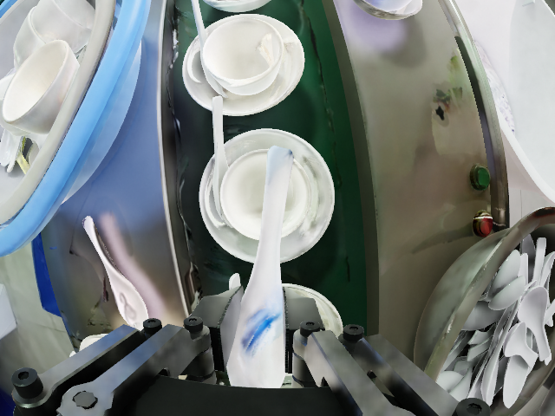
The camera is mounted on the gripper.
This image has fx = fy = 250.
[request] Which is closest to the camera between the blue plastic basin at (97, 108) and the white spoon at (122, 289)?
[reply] the blue plastic basin
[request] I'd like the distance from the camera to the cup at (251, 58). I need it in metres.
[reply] 0.23 metres
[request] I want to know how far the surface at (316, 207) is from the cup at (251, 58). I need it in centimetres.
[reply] 17 centimetres
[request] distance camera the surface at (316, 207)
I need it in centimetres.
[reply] 23 centimetres
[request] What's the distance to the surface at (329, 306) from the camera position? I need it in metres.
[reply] 0.21 metres
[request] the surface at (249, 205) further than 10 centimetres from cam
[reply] yes
